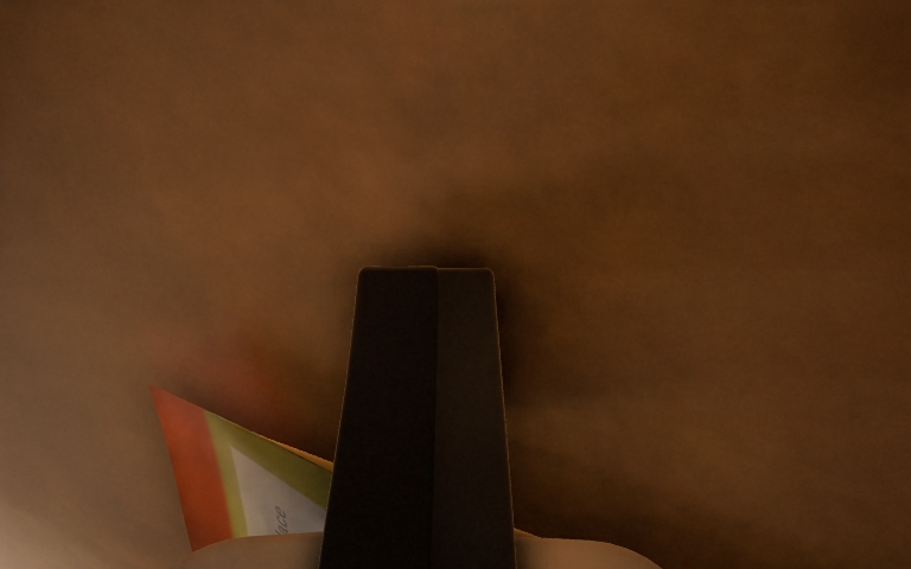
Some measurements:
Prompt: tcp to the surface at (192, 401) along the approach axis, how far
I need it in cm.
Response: 1.9 centimeters ahead.

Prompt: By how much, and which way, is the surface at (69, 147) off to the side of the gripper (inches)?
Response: Looks like 1.5 inches to the left.

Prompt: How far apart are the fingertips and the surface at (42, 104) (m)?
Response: My estimate: 0.049 meters.

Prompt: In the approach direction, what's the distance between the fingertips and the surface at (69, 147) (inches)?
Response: 0.9 inches along the approach axis.

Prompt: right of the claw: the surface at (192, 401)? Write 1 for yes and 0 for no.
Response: 0

